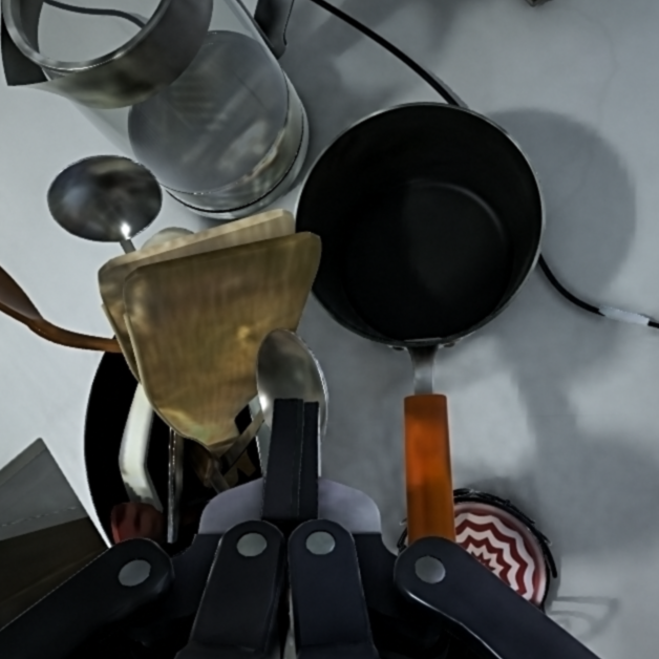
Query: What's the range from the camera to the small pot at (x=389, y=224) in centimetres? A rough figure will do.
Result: 55
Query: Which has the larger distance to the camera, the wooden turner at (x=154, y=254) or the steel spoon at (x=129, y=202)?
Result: steel spoon
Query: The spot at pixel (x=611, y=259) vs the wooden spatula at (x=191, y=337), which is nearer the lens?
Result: wooden spatula at (x=191, y=337)
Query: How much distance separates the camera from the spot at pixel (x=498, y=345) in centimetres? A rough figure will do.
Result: 52
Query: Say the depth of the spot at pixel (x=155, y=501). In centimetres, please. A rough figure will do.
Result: 43
